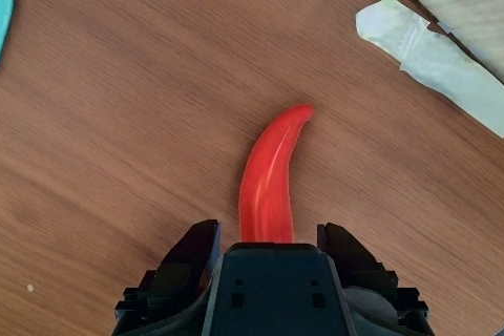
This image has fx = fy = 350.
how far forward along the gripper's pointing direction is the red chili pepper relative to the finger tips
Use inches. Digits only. 0.9
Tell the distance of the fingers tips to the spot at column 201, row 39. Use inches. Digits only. 3.9
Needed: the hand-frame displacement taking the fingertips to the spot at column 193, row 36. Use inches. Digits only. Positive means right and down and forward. (-1.4, -3.3, 1.6)
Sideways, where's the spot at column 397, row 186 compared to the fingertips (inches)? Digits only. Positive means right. 2.8
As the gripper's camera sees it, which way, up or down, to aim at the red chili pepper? up
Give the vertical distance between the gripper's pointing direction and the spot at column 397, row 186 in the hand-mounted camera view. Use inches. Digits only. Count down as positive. -0.3
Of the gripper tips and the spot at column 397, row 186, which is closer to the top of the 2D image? the spot at column 397, row 186
